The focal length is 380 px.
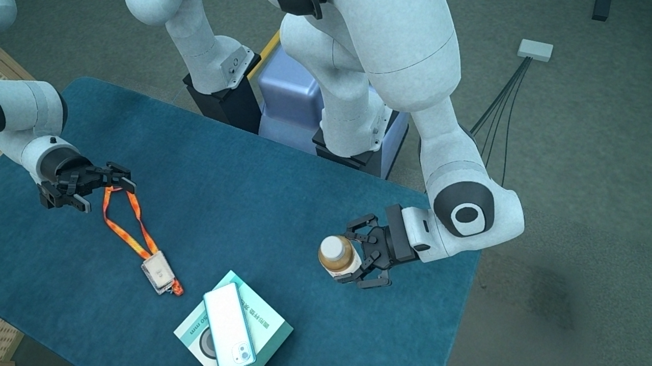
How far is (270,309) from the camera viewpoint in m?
0.76

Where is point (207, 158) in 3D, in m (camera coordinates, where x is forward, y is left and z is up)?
(1.076, 0.339, 0.071)

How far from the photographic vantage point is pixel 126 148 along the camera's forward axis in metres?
1.12

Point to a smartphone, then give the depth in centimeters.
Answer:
(228,337), 73.5 centimeters

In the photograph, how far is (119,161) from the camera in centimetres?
110.3

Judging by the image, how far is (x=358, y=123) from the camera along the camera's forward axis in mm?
920

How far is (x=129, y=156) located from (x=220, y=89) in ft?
1.10

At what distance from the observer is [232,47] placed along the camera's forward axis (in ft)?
3.79

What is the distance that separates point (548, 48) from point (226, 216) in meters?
1.98

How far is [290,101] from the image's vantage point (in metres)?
1.18

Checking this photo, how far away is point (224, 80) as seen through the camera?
3.770 feet

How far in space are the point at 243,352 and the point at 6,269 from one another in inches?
28.65

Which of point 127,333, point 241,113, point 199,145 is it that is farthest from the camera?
point 241,113

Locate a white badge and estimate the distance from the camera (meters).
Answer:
(160, 277), 0.915 meters

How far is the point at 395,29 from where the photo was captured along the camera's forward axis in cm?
37.5

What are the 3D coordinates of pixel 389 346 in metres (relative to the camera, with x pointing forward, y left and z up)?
(0.796, -0.134, -0.347)

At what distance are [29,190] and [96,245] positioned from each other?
313 mm

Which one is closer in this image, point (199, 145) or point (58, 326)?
point (58, 326)

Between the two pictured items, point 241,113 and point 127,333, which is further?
point 241,113
